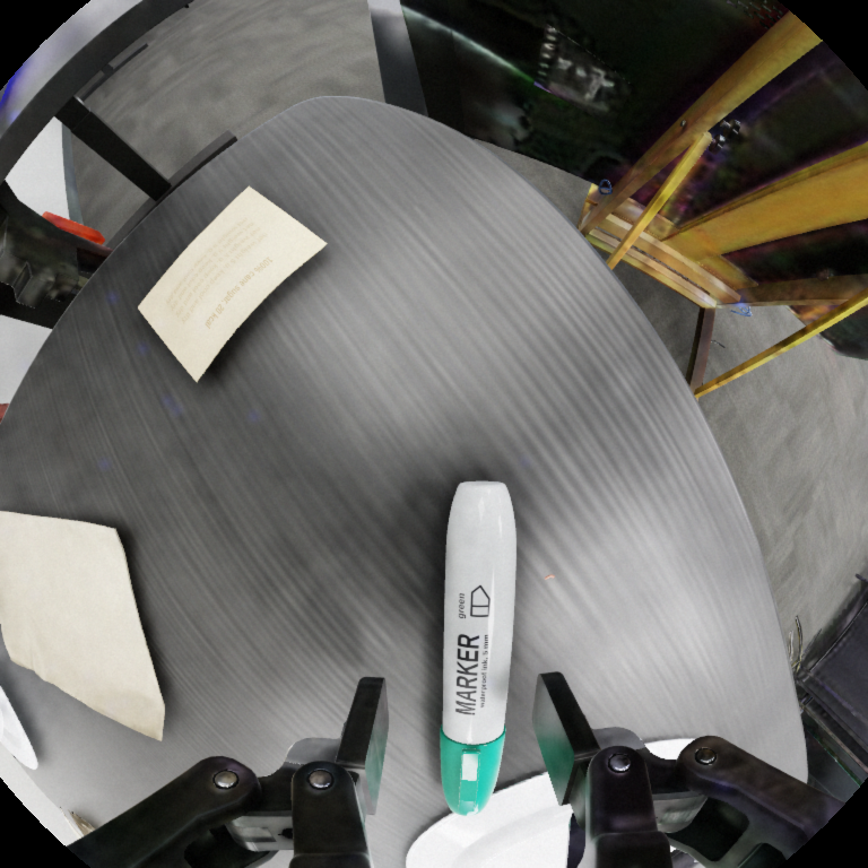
What's the planar correction from the current tool axis to the cane sugar packet (m)?
For a straight-on approach to the cane sugar packet, shift the end effector 0.078 m to the left and 0.142 m up.
Is the brown napkin @ (x=97, y=630) less than 0.087 m from where the fingers end? Write 1 for yes and 0 for no.
0
How far sideways must you move the gripper to be aligned with the point at (x=583, y=535) (m)?
Centering the tool tip on the point at (x=583, y=535) calls for a sideways translation of 0.040 m to the right.
Gripper aimed at the point at (x=354, y=576), within 0.03 m? Write 1 for yes and 0 for no.
0
